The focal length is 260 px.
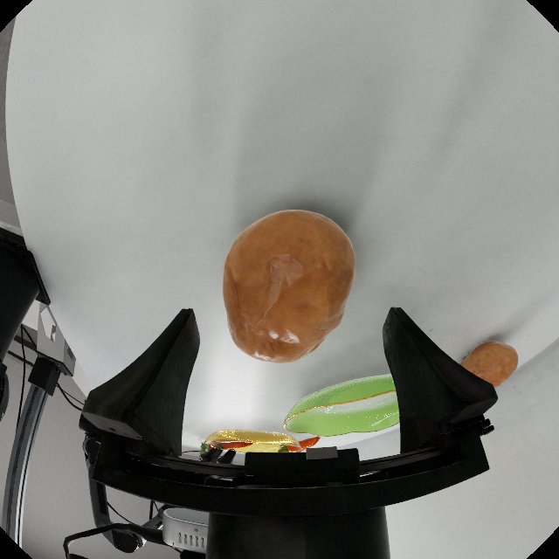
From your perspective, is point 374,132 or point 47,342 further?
point 47,342

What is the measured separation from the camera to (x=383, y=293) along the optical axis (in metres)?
0.18

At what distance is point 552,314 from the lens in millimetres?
222

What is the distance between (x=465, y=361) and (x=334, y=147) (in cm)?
32.0

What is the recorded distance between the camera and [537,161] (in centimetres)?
9.2

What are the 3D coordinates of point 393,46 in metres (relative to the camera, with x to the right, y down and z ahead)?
(0.048, -0.098, 0.069)

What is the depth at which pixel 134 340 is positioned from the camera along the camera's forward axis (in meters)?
0.24

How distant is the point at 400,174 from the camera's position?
11.4 cm

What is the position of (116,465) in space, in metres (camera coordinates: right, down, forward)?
(-0.057, 0.065, 0.060)

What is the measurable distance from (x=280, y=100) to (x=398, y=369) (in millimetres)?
136

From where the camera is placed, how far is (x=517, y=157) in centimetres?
9.4

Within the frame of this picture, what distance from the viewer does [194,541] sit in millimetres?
81

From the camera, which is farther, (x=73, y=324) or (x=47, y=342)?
(x=47, y=342)

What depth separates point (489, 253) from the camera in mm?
149

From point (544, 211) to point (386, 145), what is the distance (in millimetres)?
153

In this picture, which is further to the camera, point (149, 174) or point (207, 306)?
point (207, 306)

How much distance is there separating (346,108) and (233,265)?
8.7cm
